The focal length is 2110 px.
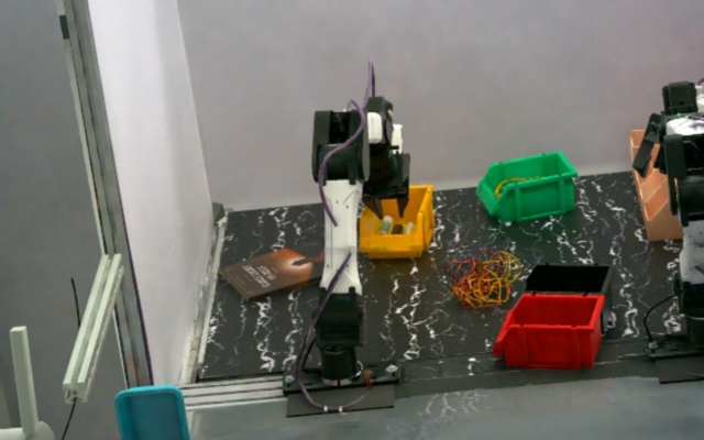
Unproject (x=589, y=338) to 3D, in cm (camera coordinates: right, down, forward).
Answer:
(39.5, 19.7, 351.0)

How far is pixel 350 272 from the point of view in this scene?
354.7 cm

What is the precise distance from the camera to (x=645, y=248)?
3925mm

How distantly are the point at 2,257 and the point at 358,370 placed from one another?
1106mm

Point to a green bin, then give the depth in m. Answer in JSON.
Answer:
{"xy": [532, 206], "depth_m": 4.091}

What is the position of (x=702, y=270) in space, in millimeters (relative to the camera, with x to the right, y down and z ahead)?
(569, 81, 3422)

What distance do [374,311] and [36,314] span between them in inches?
37.04

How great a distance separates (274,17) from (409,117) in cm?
34.1

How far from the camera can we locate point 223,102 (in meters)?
4.220

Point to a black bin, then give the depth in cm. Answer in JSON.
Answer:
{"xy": [537, 279], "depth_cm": 374.3}

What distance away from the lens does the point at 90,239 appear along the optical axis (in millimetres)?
4364

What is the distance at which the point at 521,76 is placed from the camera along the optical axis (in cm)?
419.4

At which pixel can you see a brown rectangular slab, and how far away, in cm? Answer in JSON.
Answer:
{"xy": [271, 268], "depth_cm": 400.3}

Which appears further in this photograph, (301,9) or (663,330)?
(301,9)

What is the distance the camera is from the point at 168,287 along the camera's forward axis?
12.407 feet

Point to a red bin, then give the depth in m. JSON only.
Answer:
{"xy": [530, 344], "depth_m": 3.545}

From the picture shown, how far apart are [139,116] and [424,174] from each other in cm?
79.7

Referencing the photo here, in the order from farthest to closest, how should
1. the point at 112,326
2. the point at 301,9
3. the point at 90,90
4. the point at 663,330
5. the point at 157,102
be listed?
the point at 112,326, the point at 301,9, the point at 157,102, the point at 663,330, the point at 90,90

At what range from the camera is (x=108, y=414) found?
4537 mm

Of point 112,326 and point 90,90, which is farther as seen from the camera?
point 112,326

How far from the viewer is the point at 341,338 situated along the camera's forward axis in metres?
3.557
